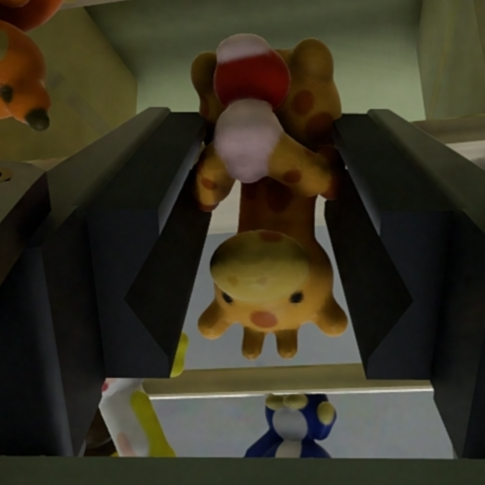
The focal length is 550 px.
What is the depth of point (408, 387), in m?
0.158
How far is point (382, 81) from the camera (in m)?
0.275
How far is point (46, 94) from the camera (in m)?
0.108
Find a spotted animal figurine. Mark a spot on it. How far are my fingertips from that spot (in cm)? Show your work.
Where the fingertips would meet: pixel (268, 167), depth: about 10.9 cm
Spotted animal figurine: pixel (242, 105), depth: about 8.7 cm
Forward = object depth - fingertip depth = 8.7 - 10.9 = -2.2 cm
Right of the fingertips: about -0.4 cm
Down from the fingertips: about -0.8 cm
Straight-line distance = sqrt(forward^2 + right^2 + down^2) = sqrt((-2.2)^2 + (-0.4)^2 + (-0.8)^2) = 2.4 cm
